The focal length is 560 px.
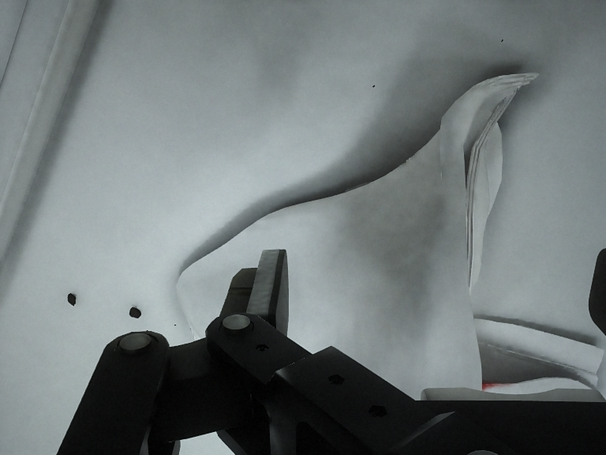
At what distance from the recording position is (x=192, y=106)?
217mm

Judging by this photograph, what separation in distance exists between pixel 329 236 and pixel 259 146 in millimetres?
48

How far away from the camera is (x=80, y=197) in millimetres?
233

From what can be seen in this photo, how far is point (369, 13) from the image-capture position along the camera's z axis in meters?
0.20

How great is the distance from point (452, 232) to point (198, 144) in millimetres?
113

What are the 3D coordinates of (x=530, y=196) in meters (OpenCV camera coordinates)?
(0.093, -0.013, 0.227)

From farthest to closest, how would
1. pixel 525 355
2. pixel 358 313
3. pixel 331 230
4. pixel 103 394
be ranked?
pixel 525 355, pixel 331 230, pixel 358 313, pixel 103 394

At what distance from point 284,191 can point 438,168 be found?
0.259ft

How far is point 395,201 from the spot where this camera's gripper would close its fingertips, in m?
0.03

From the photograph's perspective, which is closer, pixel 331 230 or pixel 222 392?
pixel 222 392

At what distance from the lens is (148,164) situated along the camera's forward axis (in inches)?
8.92

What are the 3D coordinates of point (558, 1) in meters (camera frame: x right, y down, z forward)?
(0.091, -0.081, 0.200)

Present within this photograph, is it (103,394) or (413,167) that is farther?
(413,167)

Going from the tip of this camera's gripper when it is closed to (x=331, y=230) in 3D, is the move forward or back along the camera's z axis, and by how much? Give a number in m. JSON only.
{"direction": "forward", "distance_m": 0.038}

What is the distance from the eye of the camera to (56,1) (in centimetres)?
18.2

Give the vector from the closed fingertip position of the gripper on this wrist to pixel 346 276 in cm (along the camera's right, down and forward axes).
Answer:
(-2.3, 0.7, 2.6)

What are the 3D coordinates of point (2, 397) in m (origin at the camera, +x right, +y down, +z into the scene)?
(-0.147, 0.083, 0.273)

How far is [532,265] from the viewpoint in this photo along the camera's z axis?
239mm

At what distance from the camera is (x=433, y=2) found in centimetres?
20.1

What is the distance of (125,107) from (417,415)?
0.18 meters

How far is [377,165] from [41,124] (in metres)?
0.13

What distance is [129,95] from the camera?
0.22 meters

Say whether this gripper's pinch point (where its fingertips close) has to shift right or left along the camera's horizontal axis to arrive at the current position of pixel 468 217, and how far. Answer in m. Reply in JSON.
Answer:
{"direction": "right", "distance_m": 0.021}

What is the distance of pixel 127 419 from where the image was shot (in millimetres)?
88

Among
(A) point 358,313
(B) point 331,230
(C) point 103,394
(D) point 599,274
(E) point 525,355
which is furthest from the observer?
(E) point 525,355
